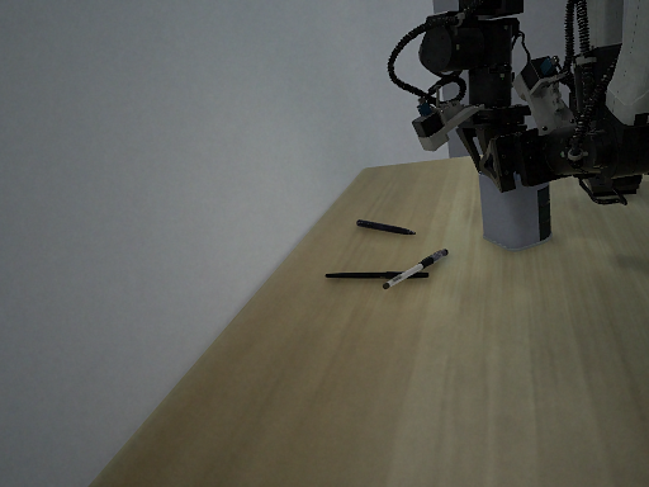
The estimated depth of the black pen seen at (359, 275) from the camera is 72.9 cm.
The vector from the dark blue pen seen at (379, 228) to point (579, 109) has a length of 39.8 cm.
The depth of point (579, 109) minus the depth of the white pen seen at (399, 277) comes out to -11.2 cm.
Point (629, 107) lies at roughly 44.2 cm from the camera.
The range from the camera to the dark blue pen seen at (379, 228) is 89.2 cm.
